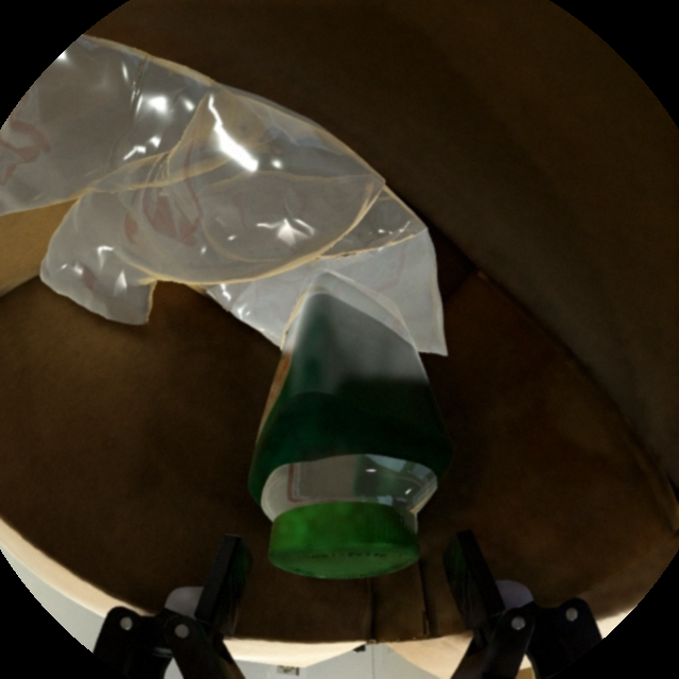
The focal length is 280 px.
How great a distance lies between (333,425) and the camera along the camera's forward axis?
8.7 centimetres

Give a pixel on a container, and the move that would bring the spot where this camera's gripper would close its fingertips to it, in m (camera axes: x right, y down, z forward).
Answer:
(316, 428), offset (-0.011, -0.048, -0.005)

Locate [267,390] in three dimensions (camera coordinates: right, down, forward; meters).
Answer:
(-0.055, 0.040, 0.204)

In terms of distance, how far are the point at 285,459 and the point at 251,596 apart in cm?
8.5

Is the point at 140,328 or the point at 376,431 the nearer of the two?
the point at 376,431

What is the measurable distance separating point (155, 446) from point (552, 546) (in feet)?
0.64

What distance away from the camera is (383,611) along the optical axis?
100 mm

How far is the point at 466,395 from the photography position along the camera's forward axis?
0.538 ft

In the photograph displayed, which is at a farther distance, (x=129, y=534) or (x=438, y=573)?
(x=438, y=573)

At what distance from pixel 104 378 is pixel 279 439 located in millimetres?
119

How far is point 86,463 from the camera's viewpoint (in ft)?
0.27

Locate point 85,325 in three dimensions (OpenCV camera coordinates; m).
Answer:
(-0.167, -0.009, 0.126)

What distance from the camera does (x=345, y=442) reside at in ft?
0.28

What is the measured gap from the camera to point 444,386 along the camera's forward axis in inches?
7.33

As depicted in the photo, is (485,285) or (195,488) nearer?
(195,488)

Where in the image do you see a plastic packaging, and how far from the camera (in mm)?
[168, 172], 63 mm

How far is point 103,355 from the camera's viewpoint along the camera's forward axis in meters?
0.12

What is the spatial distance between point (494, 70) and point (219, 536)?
0.550ft

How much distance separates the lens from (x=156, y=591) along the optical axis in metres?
0.06
